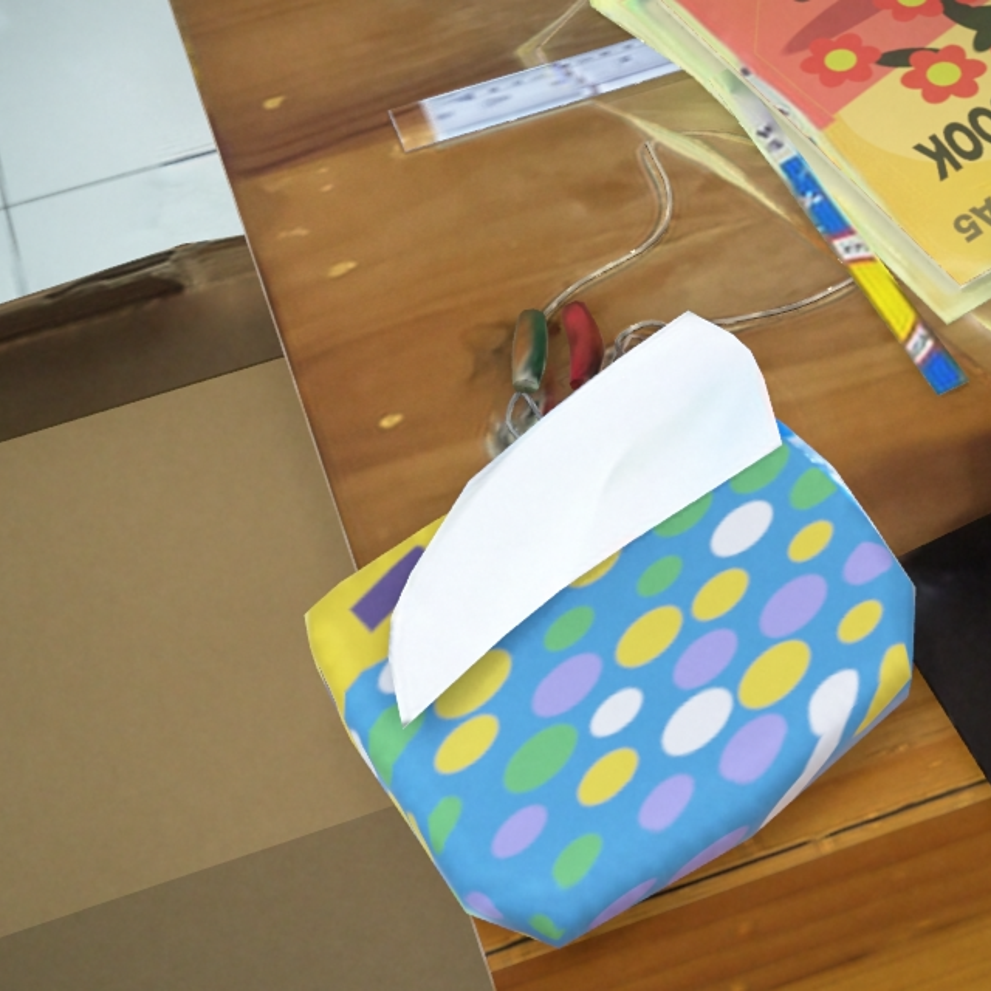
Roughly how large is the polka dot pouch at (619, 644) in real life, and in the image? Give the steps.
Actual span ≈ 19.3 cm
Edges: (396, 805), (844, 483)
Apparent span = √((844 - 396)² + (805 - 483)²) = 552 px
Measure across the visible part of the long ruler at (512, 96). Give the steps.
Actual span ≈ 11.9 cm
Edges: (396, 131), (659, 54)
Apparent span = √((659 - 396)² + (131 - 54)²) = 274 px
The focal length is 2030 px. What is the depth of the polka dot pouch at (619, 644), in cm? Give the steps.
Depth = focal length · actual span / apparent span = 2030 · 19.3 / 552 = 71.0 cm
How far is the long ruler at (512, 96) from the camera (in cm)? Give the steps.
Depth = focal length · actual span / apparent span = 2030 · 11.9 / 274 = 88.2 cm
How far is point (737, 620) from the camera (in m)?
0.689
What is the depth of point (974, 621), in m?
0.717
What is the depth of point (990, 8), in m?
0.870
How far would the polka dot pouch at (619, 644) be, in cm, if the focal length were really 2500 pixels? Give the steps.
Depth = focal length · actual span / apparent span = 2500 · 19.3 / 552 = 87.4 cm
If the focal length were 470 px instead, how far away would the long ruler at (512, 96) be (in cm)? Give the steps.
Depth = focal length · actual span / apparent span = 470 · 11.9 / 274 = 20.4 cm
